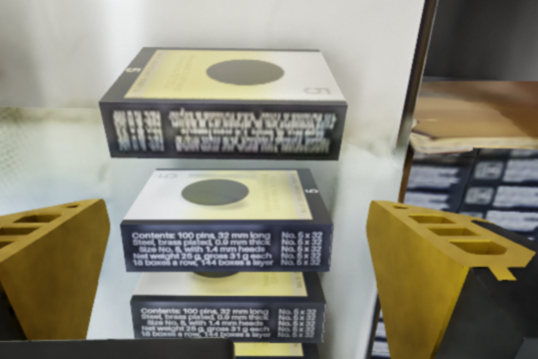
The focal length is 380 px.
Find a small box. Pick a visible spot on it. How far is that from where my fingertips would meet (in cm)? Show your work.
Where the fingertips would meet: pixel (237, 216), depth ≈ 14.0 cm
Small box: pixel (176, 92), depth ≈ 10.6 cm
Ahead = object depth - fingertip depth = 10.6 - 14.0 = -3.4 cm
Right of the fingertips ≈ -1.6 cm
Down from the fingertips ≈ -3.9 cm
Straight-line distance = √(ahead² + right² + down²) = √((-3.4)² + (-1.6)² + (-3.9)²) = 5.4 cm
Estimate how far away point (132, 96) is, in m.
0.103
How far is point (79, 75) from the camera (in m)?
0.151
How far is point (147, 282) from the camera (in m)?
0.136
